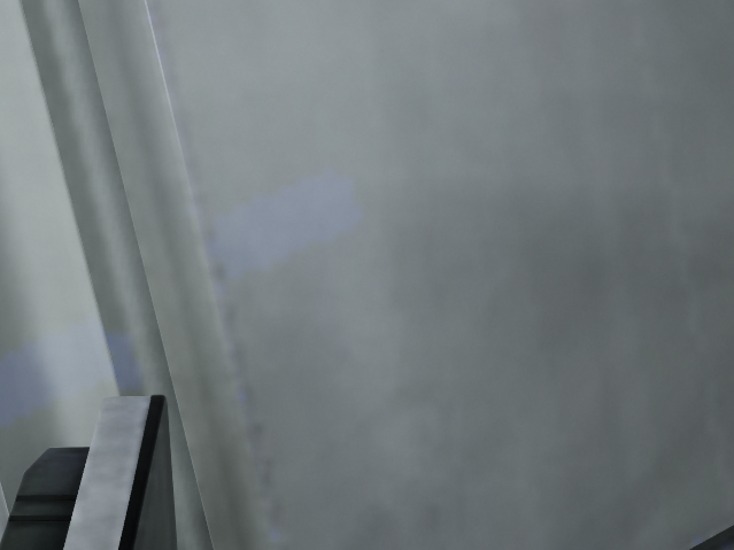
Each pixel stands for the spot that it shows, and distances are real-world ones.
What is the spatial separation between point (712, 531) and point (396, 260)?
0.274 ft

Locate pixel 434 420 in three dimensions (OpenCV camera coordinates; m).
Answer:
(0.010, 0.022, 0.222)

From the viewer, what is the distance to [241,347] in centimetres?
20.1

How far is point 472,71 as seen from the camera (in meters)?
0.227

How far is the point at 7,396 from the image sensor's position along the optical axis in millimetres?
197

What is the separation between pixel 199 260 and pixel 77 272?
1.8cm

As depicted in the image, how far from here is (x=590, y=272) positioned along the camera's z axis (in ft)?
0.796

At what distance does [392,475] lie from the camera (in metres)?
0.217

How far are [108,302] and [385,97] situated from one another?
50 millimetres

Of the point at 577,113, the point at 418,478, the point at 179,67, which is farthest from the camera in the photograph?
the point at 577,113

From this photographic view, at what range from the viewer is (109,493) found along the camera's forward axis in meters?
0.130

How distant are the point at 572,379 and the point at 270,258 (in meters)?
0.061

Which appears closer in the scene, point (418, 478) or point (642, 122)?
point (418, 478)

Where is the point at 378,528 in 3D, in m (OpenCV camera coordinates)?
(0.002, 0.037, 0.216)

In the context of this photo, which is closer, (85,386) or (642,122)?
(85,386)

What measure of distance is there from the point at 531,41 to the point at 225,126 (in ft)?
0.191

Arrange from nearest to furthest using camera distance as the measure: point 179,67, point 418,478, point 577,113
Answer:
point 179,67 < point 418,478 < point 577,113

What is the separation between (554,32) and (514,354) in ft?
0.166

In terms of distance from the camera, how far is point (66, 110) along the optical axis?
0.211 metres

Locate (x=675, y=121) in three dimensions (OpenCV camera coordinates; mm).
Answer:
(51, -25, 255)

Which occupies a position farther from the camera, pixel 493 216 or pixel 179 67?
pixel 493 216

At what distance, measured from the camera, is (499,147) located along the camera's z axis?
0.230 metres

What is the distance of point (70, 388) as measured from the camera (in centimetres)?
20.3
